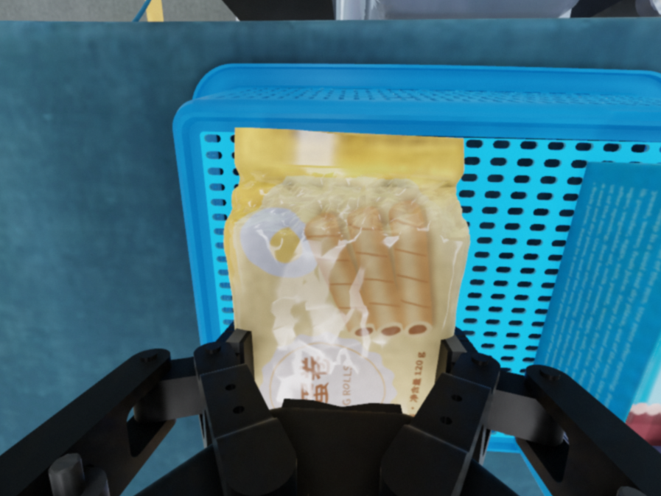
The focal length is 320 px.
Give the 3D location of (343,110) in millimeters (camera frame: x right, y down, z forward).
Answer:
(6, -61, 142)

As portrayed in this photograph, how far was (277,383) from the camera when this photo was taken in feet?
0.412

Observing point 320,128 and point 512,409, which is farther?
point 320,128

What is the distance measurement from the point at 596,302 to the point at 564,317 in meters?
0.020

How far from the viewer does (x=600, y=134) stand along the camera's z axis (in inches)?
5.44

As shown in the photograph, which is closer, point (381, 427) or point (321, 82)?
point (381, 427)

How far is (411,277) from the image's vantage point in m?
0.108

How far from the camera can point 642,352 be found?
0.359 ft

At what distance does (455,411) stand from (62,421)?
9.0cm

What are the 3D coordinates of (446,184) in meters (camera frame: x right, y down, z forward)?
(0.041, -0.023, 0.113)

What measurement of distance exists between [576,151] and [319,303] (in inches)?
5.25

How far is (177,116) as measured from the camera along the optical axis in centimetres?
14.8

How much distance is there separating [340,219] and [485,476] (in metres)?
0.076

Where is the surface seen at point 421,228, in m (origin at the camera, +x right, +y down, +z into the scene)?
(0.030, -0.007, 0.104)

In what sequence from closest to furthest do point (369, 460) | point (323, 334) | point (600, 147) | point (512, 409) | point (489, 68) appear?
point (369, 460), point (512, 409), point (323, 334), point (600, 147), point (489, 68)

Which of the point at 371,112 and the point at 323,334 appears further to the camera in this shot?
the point at 371,112

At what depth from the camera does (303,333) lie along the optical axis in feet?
0.391

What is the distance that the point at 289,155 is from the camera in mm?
115

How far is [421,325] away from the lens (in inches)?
4.46

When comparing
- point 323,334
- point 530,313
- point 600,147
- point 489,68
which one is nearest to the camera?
point 323,334

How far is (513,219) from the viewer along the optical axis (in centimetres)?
15.1

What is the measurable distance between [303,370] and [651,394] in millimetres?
126

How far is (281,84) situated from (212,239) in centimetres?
13.5
